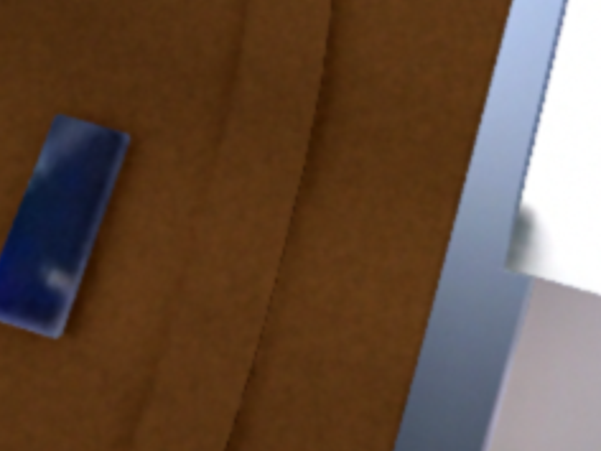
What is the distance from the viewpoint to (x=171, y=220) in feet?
0.60

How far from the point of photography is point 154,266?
18.5cm

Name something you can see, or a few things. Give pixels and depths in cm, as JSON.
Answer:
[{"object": "dark blue rectangular slab", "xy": [29, 250], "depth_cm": 19.0}]

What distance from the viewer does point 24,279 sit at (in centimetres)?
18.9

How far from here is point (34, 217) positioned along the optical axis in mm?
190

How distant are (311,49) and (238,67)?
0.02 metres

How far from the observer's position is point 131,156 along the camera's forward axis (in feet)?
0.62

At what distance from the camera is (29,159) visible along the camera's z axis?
196 mm

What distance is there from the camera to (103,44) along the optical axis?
19.5 centimetres

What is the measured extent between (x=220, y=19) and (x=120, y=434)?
0.12 meters

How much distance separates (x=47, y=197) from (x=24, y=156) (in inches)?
0.60

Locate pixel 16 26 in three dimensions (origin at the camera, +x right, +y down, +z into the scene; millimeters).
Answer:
(-80, -58, 200)

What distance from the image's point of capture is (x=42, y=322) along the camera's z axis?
0.613 feet

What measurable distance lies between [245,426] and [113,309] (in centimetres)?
4.9

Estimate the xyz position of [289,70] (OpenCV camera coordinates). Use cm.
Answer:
(-0.2, -4.4, 18.0)
